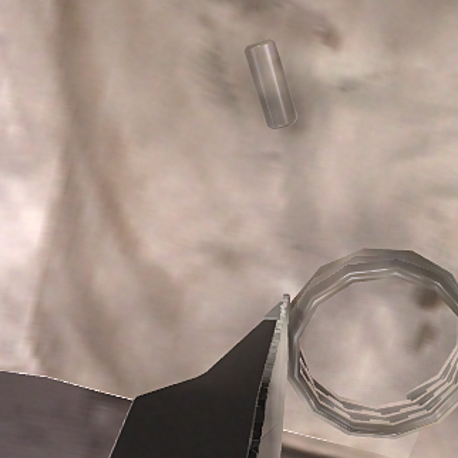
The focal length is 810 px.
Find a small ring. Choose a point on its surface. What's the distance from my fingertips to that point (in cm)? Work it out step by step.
Where the fingertips would meet: pixel (381, 313), depth ≈ 10.7 cm
Small ring: pixel (421, 407), depth ≈ 10.7 cm
Ahead = object depth - fingertip depth = 10.7 - 10.7 = 0.0 cm
Right of the fingertips ≈ 0.5 cm
Down from the fingertips ≈ 1.2 cm
Straight-line distance = √(ahead² + right² + down²) = √(0.0² + 0.5² + 1.2²) = 1.3 cm
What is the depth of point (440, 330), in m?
0.126
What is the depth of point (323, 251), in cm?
12.2
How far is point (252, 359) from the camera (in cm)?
8.1
